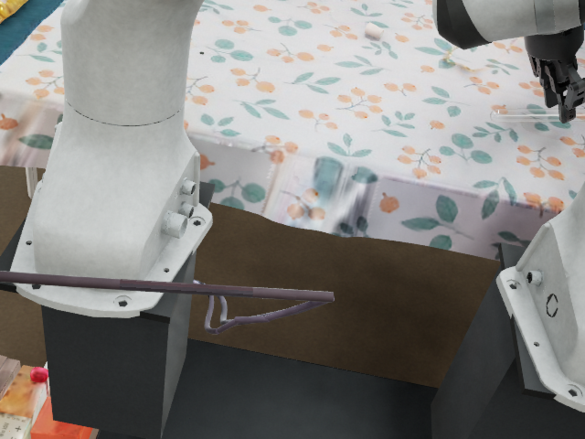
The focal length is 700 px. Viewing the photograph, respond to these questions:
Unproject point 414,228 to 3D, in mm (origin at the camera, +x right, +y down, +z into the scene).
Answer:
(161, 11, 927)

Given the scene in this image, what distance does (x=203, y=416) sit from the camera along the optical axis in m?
1.194

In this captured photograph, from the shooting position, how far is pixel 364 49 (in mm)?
1122

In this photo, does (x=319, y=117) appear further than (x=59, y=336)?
Yes

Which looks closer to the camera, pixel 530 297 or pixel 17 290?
pixel 17 290

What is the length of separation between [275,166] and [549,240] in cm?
34.9

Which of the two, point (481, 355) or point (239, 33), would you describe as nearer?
point (481, 355)

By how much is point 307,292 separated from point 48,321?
33.3cm

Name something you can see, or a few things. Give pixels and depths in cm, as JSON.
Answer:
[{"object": "glass tube", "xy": [519, 117], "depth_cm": 100.6}]

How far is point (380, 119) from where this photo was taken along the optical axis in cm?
96.9

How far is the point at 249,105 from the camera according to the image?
0.941 m

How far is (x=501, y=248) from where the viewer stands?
2.594 feet

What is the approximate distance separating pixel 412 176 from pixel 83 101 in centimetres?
43.2

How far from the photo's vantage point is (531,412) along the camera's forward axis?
778 mm

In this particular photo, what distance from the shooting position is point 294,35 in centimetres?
112.1

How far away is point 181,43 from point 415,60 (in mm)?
612

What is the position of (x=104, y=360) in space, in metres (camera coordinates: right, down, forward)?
(-0.216, 0.163, 0.809)

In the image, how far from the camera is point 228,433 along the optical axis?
117.7 cm
